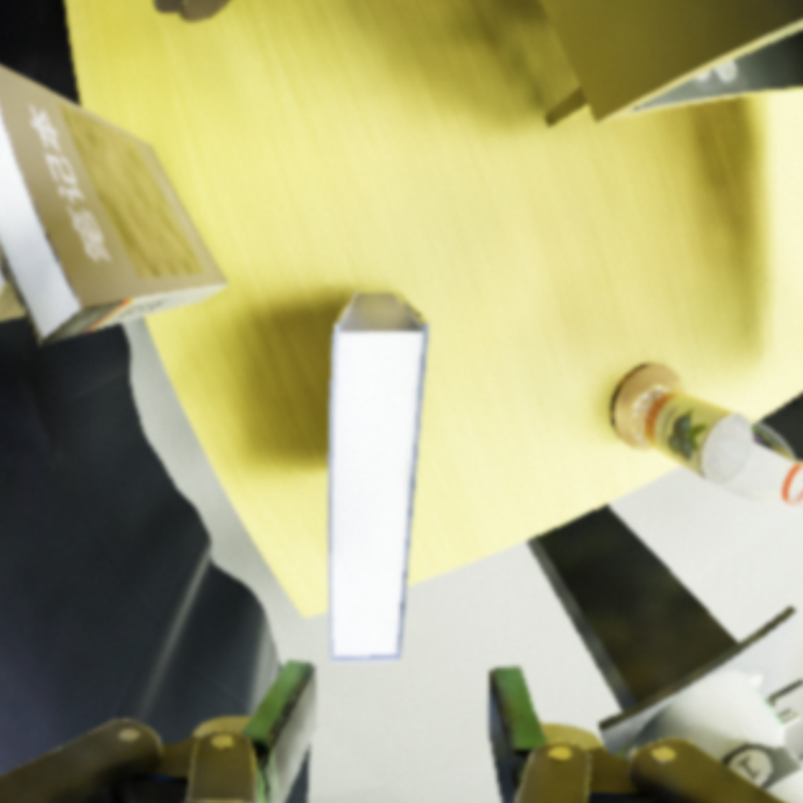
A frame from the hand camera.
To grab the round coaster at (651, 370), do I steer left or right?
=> Right.
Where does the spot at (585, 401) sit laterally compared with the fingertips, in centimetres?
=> Close to 16.4 cm right.
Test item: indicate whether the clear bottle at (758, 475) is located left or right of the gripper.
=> Pretty sure it's right.
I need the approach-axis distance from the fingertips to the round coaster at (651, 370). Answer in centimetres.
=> Close to 32.8 cm.
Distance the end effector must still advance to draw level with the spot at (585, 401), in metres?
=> It's 0.339 m.
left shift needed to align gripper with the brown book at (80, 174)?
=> Yes.
